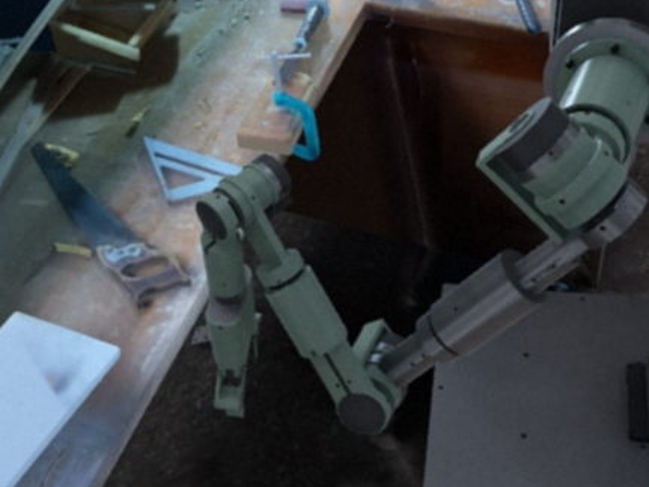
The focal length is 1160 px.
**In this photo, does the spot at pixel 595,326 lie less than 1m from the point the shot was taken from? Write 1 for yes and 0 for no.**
0

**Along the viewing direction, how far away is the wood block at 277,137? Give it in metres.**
approx. 2.11m

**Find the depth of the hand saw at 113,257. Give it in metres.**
approx. 1.97m

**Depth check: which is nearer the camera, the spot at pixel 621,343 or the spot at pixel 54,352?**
the spot at pixel 54,352

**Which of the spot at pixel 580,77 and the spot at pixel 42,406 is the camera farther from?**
the spot at pixel 42,406

